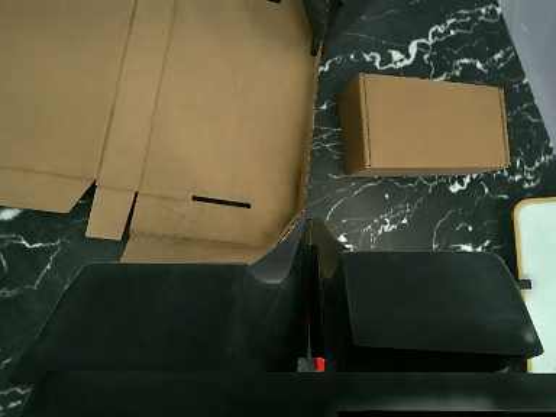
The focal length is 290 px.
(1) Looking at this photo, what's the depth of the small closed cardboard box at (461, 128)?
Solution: Around 29.3cm
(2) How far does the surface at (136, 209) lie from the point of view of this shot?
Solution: Around 24.8cm
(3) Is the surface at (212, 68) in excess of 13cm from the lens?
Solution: Yes
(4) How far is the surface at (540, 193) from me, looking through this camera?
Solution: Around 37.6cm
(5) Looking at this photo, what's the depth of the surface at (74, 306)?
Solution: Around 3.6cm
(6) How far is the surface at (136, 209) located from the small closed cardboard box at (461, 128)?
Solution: Around 32.2cm
